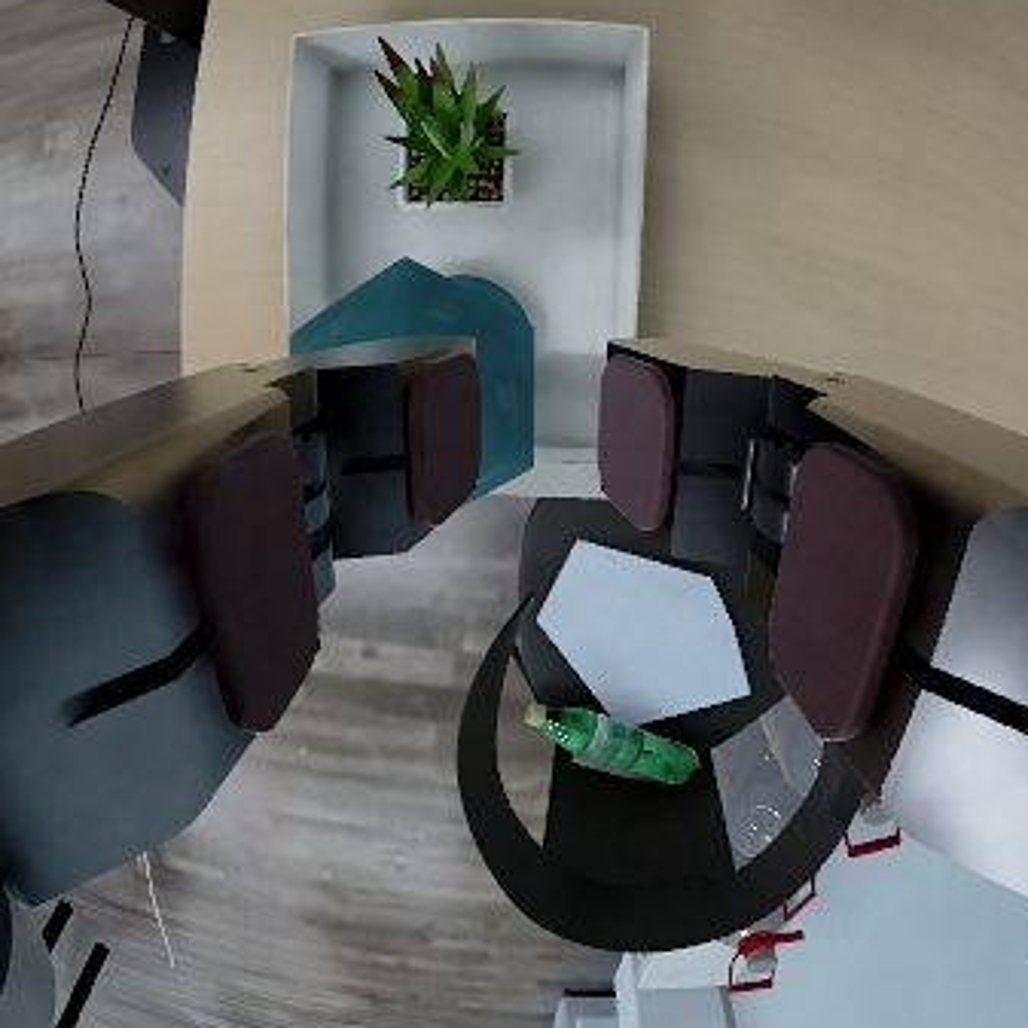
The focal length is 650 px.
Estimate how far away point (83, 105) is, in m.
0.834
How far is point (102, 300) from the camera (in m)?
1.006
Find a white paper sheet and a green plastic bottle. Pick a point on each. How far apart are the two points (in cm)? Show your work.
White paper sheet: pixel (648, 614), depth ~ 86.3 cm
Green plastic bottle: pixel (660, 754), depth ~ 90.3 cm
Offset in the image plane ~ 21.4 cm
Depth offset = 90.3 - 86.3 = 4.0 cm
Distance = sqrt(offset in the image plane**2 + depth offset**2) = sqrt(21.4**2 + 4.0**2) = 21.8 cm
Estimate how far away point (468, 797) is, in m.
0.727
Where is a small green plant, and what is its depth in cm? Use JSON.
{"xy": [446, 138], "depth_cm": 24.6}
